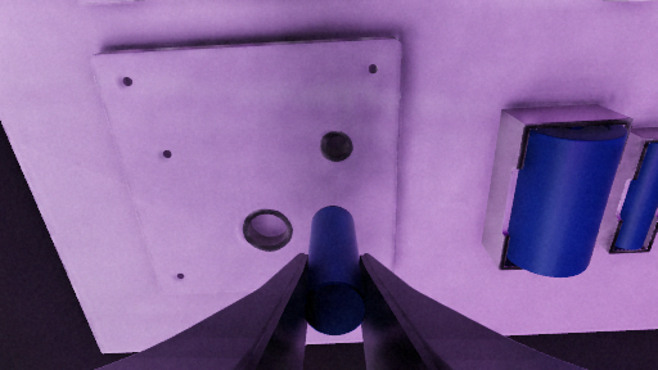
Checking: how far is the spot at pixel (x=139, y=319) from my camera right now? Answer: The estimated depth of the spot at pixel (x=139, y=319) from the camera is 20.6 cm.
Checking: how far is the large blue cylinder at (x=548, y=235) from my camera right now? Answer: The estimated depth of the large blue cylinder at (x=548, y=235) from the camera is 14.8 cm.
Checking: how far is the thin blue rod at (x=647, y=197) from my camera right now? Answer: The estimated depth of the thin blue rod at (x=647, y=197) from the camera is 16.0 cm.
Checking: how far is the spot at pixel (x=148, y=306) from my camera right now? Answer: The estimated depth of the spot at pixel (x=148, y=306) from the camera is 20.2 cm.
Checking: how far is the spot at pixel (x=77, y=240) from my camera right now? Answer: The estimated depth of the spot at pixel (x=77, y=240) from the camera is 18.3 cm.
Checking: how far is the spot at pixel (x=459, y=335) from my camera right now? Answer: The estimated depth of the spot at pixel (x=459, y=335) from the camera is 5.0 cm.
